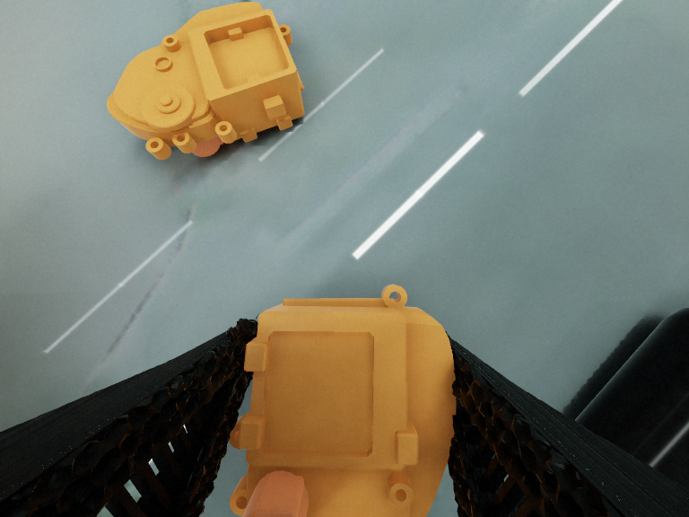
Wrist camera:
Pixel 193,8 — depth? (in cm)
Pixel 193,8 sits about 16.0 centimetres away.
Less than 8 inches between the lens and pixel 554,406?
Yes.
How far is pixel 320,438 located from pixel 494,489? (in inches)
My estimate is 1.9 inches.
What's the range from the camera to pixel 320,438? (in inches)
Approximately 2.9 inches.
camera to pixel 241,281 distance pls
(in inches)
5.3 inches, roughly.
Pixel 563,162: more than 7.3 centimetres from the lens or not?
Yes.
